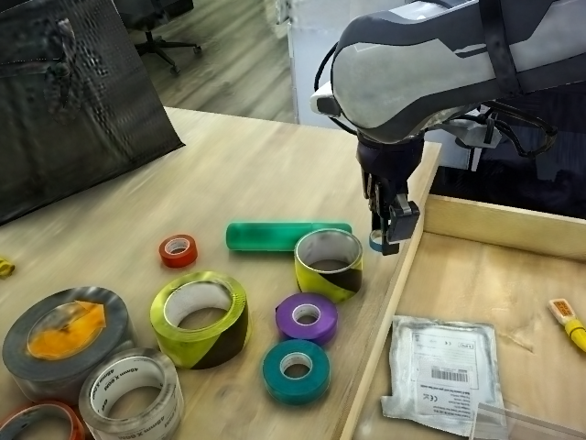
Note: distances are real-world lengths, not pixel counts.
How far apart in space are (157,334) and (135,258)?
20.1 cm

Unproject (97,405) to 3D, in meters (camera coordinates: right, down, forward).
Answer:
(-0.198, 0.188, 0.527)

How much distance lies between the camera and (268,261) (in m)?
0.722

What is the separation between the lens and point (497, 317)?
80.7 centimetres

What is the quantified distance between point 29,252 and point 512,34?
72.4 centimetres

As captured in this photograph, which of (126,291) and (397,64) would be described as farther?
(126,291)

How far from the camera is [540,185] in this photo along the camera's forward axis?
2275 mm

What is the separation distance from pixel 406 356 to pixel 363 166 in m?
0.313

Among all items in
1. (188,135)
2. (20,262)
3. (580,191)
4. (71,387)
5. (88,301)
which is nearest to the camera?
(71,387)

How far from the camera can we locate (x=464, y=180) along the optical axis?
92.45 inches

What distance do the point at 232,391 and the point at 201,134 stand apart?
23.49 inches

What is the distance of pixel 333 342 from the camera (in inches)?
23.84

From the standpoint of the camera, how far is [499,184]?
7.551ft

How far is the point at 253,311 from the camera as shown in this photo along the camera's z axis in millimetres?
653

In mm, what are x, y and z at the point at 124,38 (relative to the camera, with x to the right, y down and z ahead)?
(-276, -299, 855)

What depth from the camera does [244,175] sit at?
2.952 ft

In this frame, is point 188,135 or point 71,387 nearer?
point 71,387
